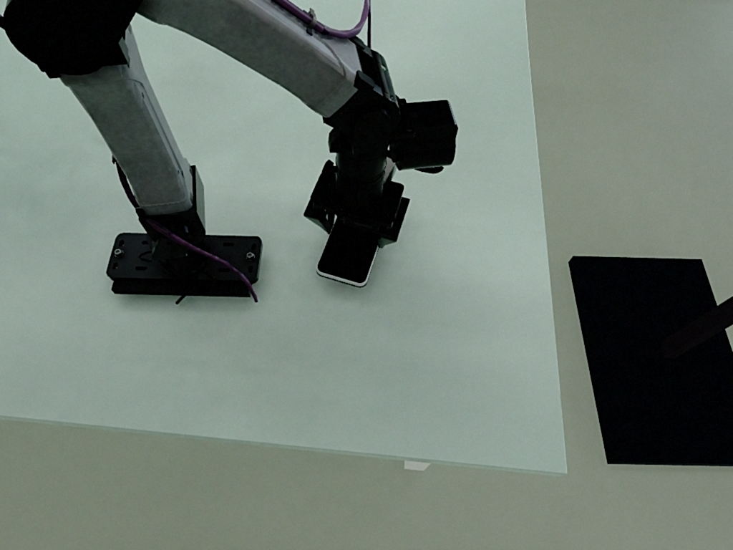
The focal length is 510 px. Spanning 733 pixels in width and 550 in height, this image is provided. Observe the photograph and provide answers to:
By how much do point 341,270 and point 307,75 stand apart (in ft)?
0.992

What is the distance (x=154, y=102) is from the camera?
1.511 feet

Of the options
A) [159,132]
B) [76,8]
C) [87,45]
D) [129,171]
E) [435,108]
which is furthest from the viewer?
[435,108]

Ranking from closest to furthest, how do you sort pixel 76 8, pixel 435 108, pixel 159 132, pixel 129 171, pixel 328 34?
pixel 76 8 < pixel 328 34 < pixel 159 132 < pixel 129 171 < pixel 435 108

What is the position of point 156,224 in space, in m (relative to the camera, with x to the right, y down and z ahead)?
(-0.229, -0.055, 0.554)

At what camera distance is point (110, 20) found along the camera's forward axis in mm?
340

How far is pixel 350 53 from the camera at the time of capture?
44.8cm

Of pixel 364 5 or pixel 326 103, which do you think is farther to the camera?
pixel 364 5

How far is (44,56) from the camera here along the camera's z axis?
354 millimetres

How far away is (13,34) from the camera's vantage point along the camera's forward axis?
13.25 inches

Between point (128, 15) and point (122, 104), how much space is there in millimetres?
103

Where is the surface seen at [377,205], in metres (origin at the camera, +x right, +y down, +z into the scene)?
(0.014, -0.085, 0.625)

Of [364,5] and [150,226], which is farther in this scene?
[150,226]

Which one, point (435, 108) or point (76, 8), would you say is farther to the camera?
point (435, 108)

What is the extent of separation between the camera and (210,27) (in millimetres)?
378

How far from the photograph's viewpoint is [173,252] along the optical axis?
23.68 inches

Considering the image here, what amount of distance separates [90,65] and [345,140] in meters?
0.244

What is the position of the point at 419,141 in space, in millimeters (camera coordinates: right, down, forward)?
(56, -142, 541)

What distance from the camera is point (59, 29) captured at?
33.9 cm

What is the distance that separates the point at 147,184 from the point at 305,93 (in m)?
0.195

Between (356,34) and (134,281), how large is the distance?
0.432 meters

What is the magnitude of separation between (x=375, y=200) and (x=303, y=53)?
225 mm

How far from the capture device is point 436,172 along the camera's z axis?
1.928 feet
